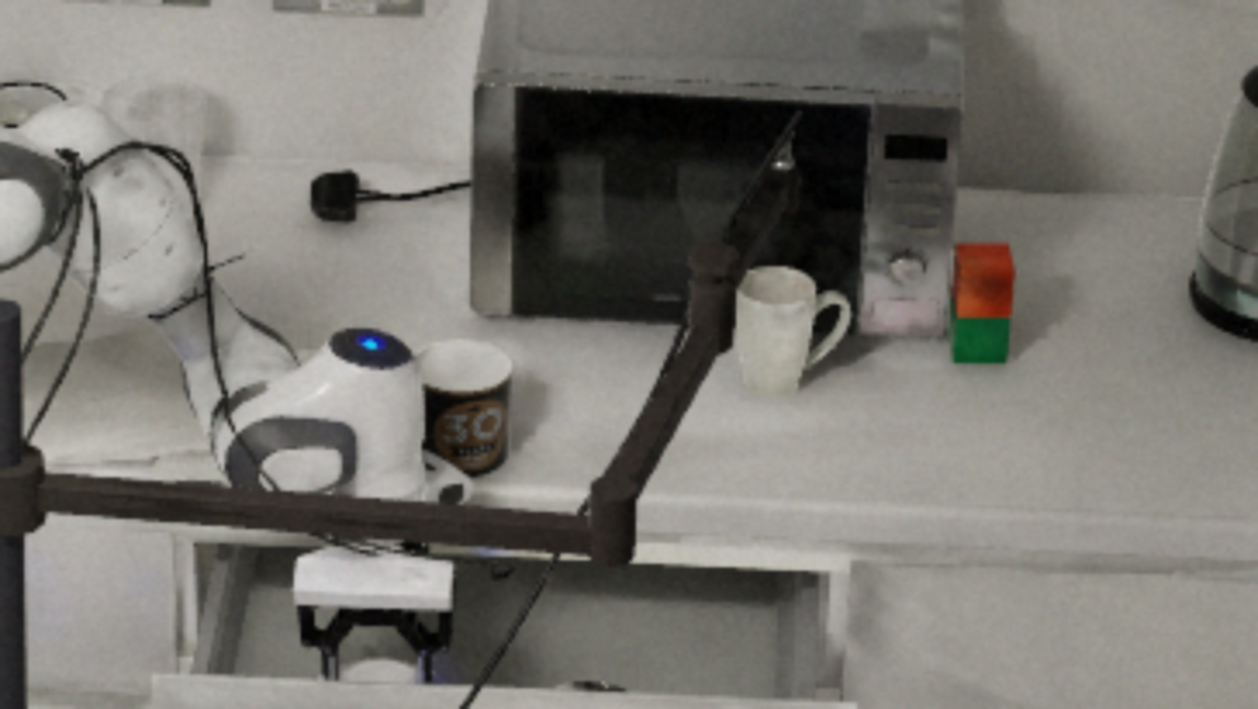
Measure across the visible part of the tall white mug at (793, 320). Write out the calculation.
True span ~ 10.9 cm
Edge pixels: (793, 269), (793, 390)
Span in pixels = 390 - 269 = 121 px
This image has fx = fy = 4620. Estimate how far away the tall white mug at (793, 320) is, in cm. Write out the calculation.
Distance from the camera = focal length * true span / span in pixels = 4620 * 10.9 / 121 = 416.2 cm
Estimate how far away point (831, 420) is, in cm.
414.0
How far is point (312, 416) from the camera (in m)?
3.817
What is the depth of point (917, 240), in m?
4.173
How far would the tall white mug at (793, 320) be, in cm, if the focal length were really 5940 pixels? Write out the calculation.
Distance from the camera = focal length * true span / span in pixels = 5940 * 10.9 / 121 = 535.1 cm
